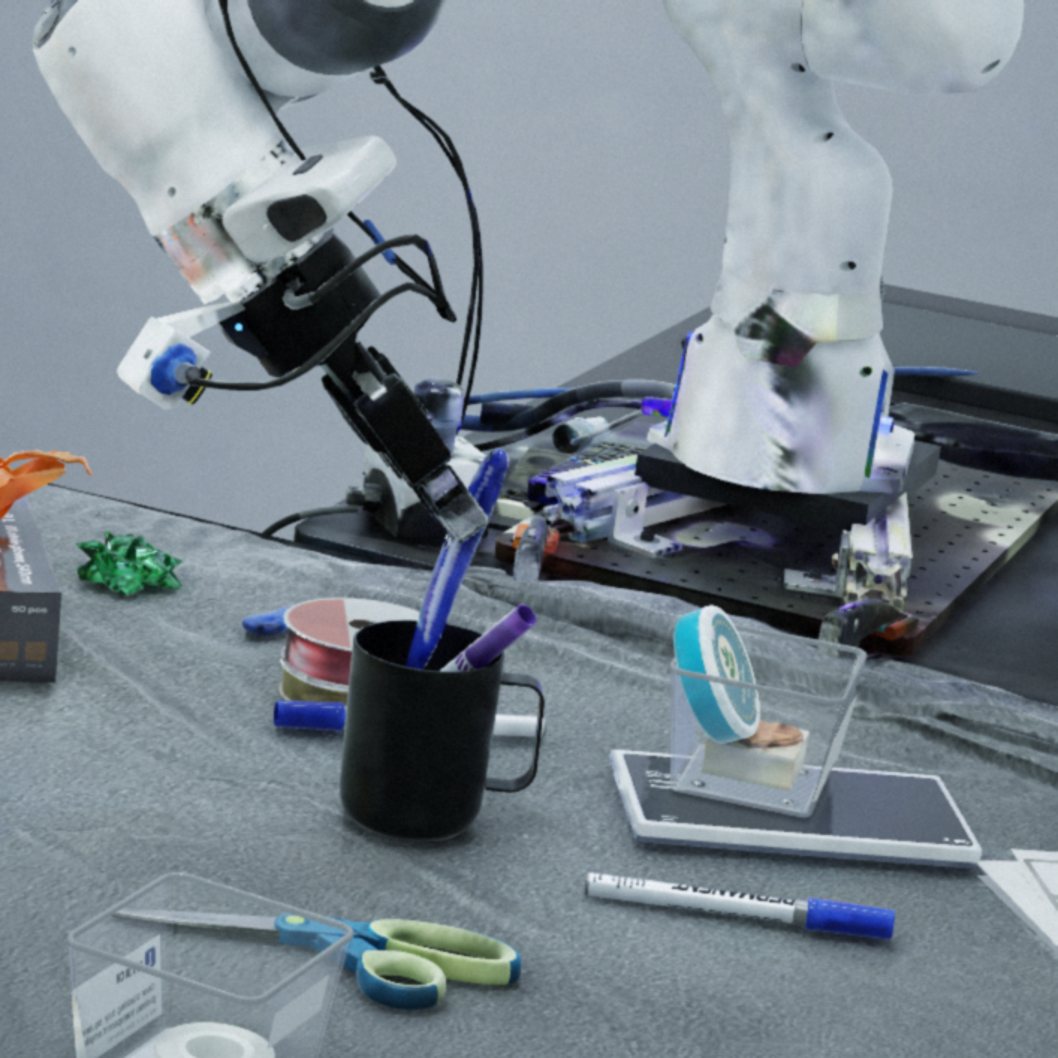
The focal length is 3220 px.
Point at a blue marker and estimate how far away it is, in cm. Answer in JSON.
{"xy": [701, 903], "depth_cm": 170.2}
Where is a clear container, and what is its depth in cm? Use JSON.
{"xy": [151, 968], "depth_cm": 139.7}
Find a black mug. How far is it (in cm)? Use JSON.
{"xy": [422, 745], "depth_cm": 173.1}
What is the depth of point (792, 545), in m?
2.32
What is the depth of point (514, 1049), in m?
1.53
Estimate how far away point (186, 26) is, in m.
1.67
